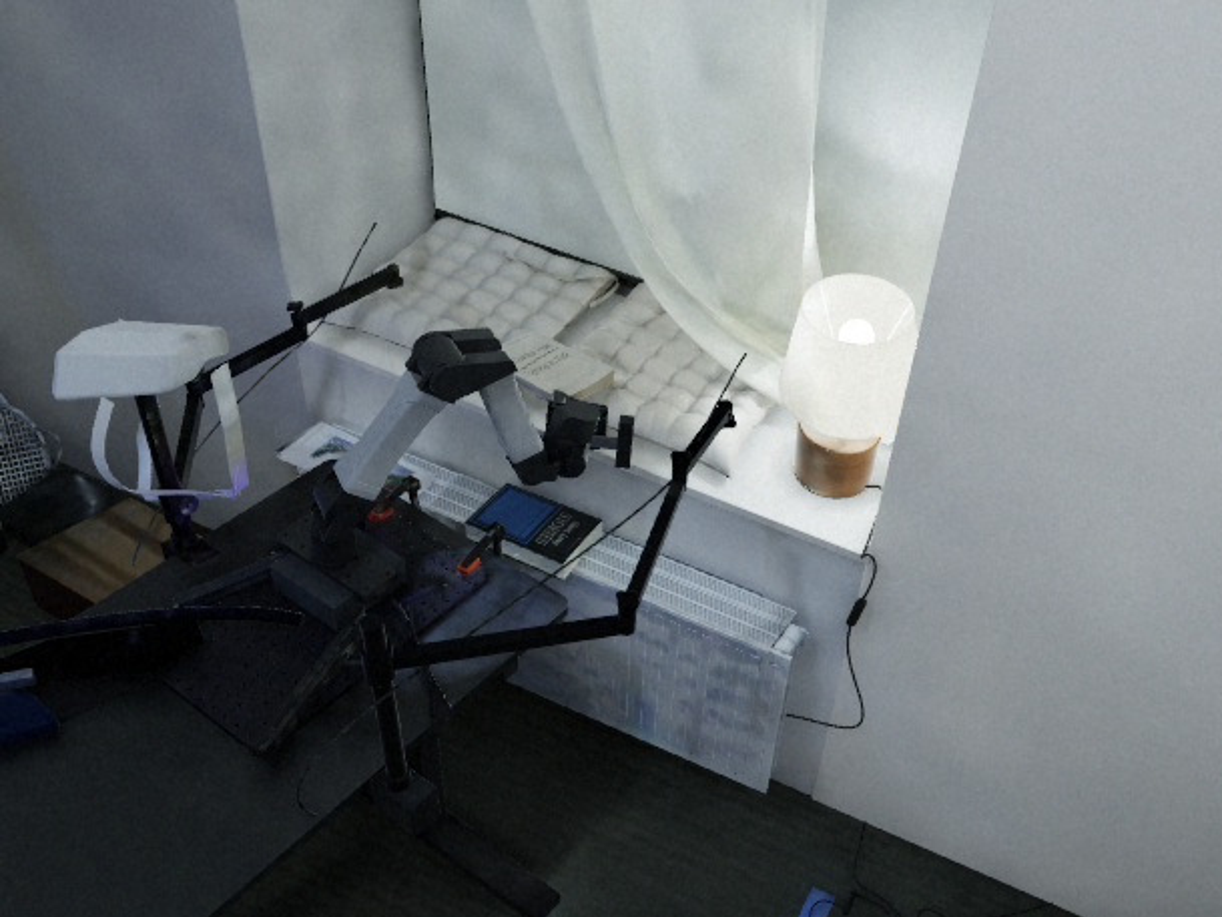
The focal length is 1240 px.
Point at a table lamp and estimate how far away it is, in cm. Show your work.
Position in the image: (861, 334)
Endpoints: (816, 494), (867, 274)
Size in the image = sqrt((867 - 816)^2 + (494 - 274)^2) = 226 px
Actual size: about 40.1 cm
Distance = focal length * actual size / size in the image = 1240 * 40.1 / 226 = 220.0 cm
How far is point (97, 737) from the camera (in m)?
1.715
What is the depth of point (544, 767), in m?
2.635
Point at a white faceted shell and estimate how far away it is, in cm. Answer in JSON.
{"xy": [175, 356], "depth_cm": 173.5}
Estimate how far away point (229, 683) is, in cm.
179.3
